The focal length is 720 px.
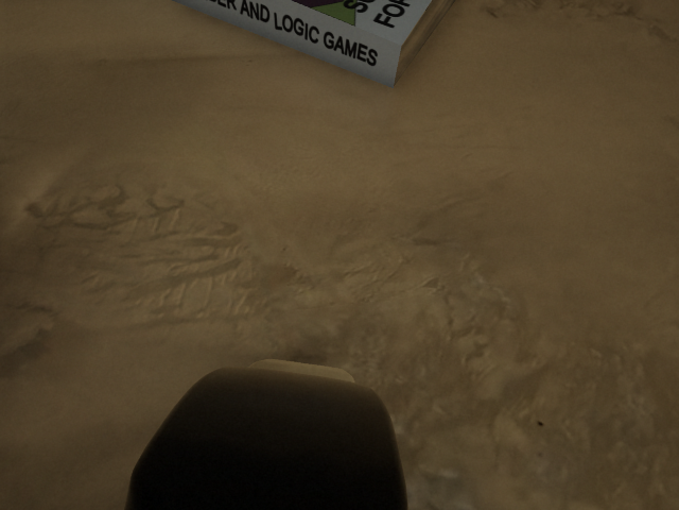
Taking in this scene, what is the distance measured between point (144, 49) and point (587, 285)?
0.688 ft

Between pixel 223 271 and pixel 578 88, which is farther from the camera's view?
pixel 578 88

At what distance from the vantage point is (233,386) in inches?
3.65

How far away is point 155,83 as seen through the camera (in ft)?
0.992

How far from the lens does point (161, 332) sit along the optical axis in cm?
23.2

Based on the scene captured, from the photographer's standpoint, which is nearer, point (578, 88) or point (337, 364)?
point (337, 364)

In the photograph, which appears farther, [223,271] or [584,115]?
[584,115]

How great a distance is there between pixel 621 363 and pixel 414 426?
77 millimetres

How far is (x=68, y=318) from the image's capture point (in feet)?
0.761

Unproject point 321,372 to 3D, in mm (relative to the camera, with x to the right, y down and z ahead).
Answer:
(-4, 26, 157)

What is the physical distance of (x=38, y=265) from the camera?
9.57 inches

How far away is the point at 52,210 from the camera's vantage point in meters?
0.257

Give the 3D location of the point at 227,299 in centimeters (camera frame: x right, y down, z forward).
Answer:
(-3.8, 1.5, 24.2)

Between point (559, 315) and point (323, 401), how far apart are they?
0.587 ft

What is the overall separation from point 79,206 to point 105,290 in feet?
0.128

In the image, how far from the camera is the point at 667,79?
0.338m

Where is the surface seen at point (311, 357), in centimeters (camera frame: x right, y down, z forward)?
(-0.9, 3.3, 23.2)

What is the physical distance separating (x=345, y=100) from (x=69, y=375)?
0.160m

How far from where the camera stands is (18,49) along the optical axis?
307mm

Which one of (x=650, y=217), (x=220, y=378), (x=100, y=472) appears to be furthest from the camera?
(x=650, y=217)

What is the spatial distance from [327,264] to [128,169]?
86mm

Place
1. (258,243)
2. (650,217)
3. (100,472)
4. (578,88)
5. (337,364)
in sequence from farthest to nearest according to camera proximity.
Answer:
(578,88), (650,217), (258,243), (337,364), (100,472)

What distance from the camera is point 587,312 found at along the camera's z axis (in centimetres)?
25.3
